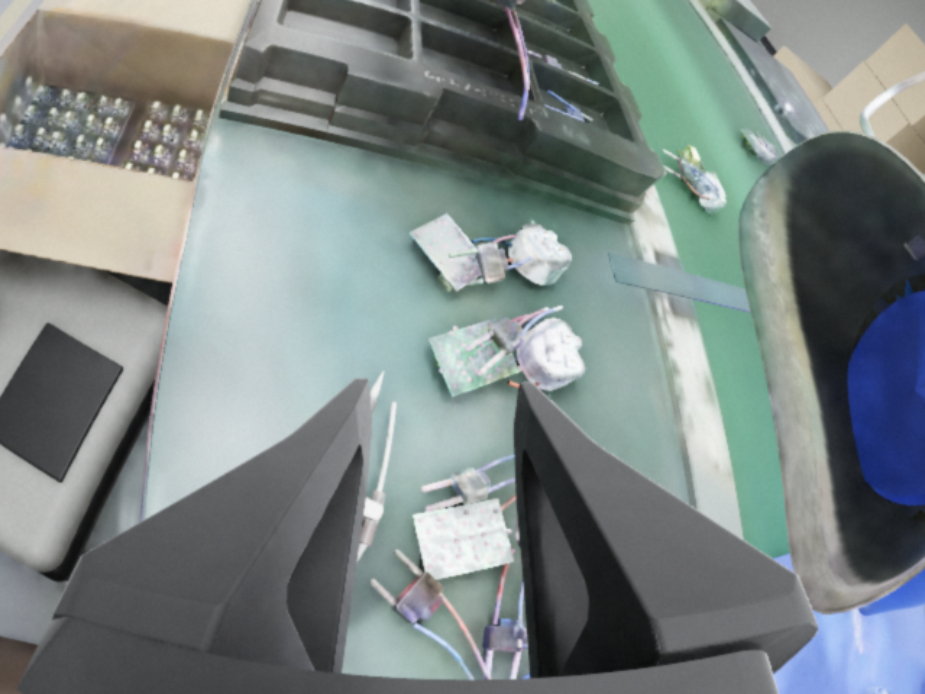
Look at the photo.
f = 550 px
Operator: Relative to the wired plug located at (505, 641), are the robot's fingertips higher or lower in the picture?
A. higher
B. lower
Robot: A
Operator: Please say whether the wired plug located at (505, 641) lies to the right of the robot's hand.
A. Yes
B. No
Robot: A
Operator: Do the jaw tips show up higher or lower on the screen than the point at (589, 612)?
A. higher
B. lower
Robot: A
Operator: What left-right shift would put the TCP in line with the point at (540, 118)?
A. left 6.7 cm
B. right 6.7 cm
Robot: B
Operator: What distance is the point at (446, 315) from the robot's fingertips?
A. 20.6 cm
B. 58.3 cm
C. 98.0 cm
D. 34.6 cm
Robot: A
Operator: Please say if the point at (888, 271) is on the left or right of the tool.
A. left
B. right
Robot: B
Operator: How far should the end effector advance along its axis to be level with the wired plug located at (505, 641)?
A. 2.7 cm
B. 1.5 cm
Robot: A
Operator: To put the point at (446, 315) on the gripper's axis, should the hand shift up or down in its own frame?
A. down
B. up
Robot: A
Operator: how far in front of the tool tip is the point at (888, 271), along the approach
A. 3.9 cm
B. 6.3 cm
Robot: B
